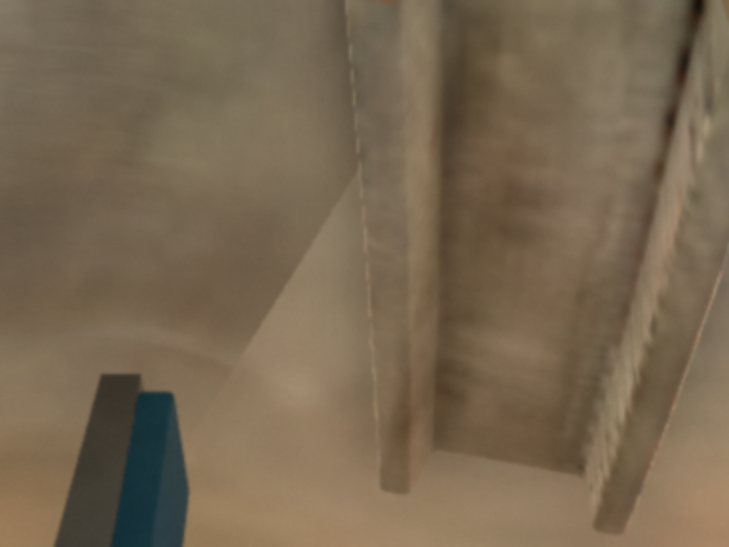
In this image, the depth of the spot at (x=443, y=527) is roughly 17.9cm.
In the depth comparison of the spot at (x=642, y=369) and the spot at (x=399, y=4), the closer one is the spot at (x=399, y=4).
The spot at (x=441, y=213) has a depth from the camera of 10.3cm.
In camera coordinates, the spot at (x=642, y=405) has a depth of 11.0cm.
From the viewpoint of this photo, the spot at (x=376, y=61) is 8.1cm away.
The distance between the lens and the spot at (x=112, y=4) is 8.8cm.
